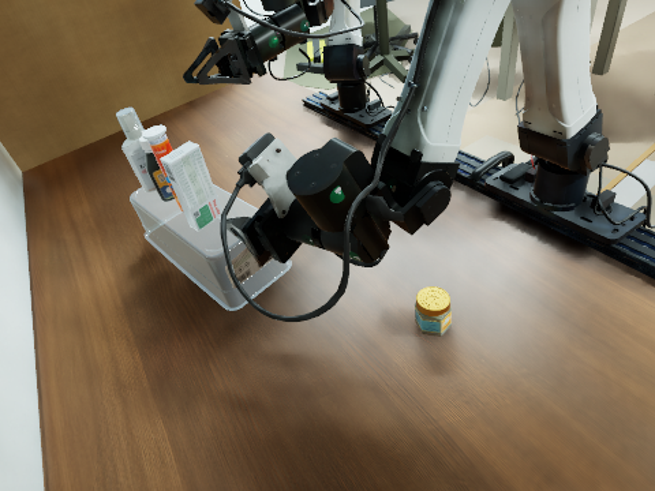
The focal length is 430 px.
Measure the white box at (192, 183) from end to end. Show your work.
Physical size: about 12.4 cm
Opposite edges: (177, 148), (211, 223)
Apparent size = sqrt((211 - 177)^2 + (223 - 148)^2) = 82 px
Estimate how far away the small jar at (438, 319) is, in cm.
51.4
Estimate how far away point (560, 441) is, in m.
0.421
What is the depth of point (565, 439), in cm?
42.1
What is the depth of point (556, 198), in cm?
59.1
